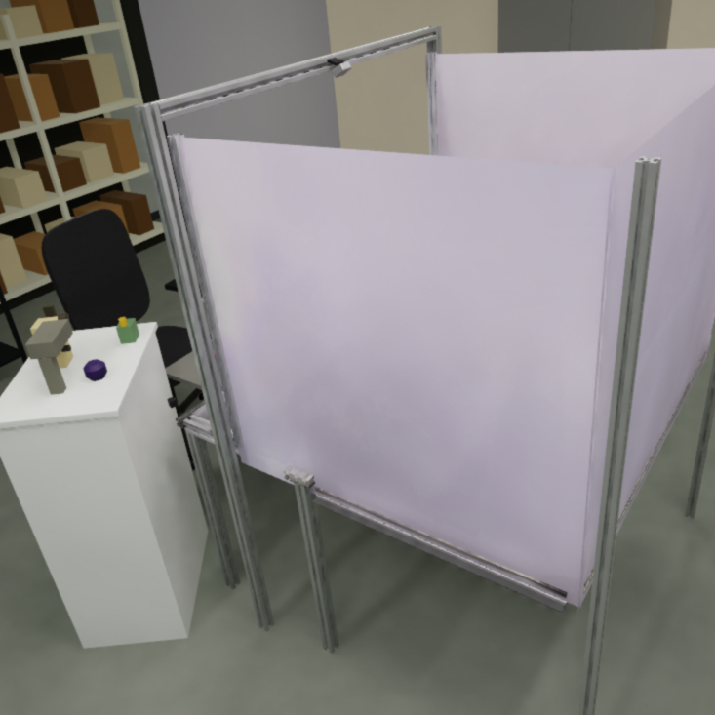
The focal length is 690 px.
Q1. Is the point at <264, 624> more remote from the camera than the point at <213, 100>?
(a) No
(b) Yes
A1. b

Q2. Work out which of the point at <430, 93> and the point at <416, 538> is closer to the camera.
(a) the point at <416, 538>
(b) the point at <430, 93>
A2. a

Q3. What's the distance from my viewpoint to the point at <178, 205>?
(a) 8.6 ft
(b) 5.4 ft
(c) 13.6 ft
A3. b

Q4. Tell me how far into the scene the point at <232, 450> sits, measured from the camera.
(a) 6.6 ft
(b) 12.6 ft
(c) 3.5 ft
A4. a

